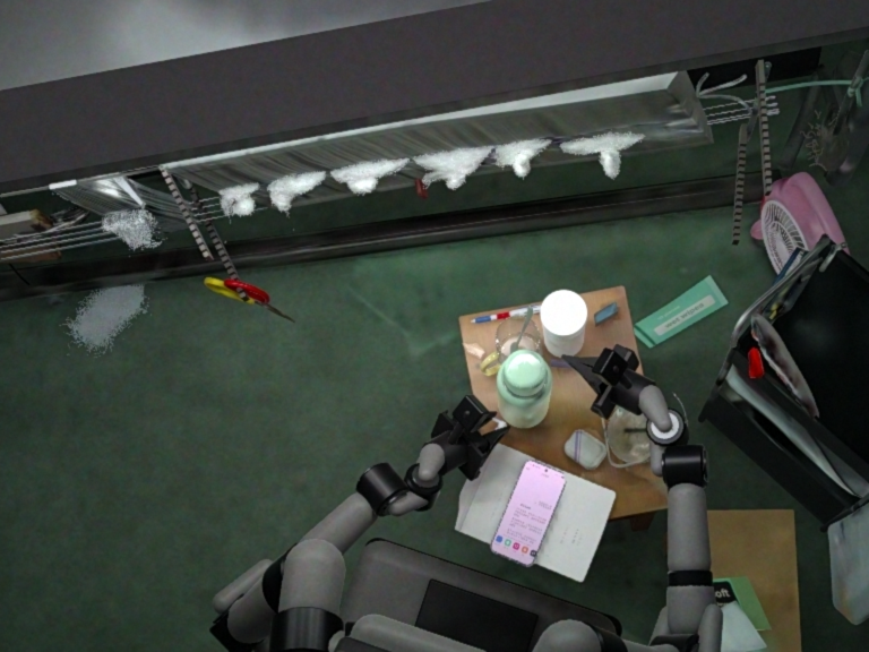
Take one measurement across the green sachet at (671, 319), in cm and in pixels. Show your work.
Real span ≈ 18.1 cm
Endpoints: (641, 339), (719, 288)
Span in the image = √((719 − 641)² + (339 − 288)²) = 93 px
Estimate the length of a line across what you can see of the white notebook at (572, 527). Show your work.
Real span ≈ 14.9 cm
Endpoints: (557, 572), (589, 482)
Span in the image = √((589 − 557)² + (572 − 482)²) = 96 px
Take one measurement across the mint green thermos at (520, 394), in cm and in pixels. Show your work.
Real span ≈ 7.9 cm
Endpoints: (497, 394), (551, 394)
Span in the image = 551 − 497 = 54 px
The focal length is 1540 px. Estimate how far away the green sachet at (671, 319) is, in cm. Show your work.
Depth = focal length × real span ÷ span in the image = 1540 × 18.1 ÷ 93 = 299.7 cm
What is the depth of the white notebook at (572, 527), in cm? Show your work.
Depth = focal length × real span ÷ span in the image = 1540 × 14.9 ÷ 96 = 239.0 cm
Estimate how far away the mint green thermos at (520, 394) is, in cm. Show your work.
Depth = focal length × real span ÷ span in the image = 1540 × 7.9 ÷ 54 = 225.3 cm
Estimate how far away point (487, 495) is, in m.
2.43
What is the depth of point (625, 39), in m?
1.65
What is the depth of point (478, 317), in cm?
250.2
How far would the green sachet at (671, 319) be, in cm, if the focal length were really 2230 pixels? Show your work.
Depth = focal length × real span ÷ span in the image = 2230 × 18.1 ÷ 93 = 434.0 cm
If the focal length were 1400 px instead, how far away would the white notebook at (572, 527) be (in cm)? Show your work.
Depth = focal length × real span ÷ span in the image = 1400 × 14.9 ÷ 96 = 217.3 cm
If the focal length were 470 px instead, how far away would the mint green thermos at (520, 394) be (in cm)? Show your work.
Depth = focal length × real span ÷ span in the image = 470 × 7.9 ÷ 54 = 68.8 cm
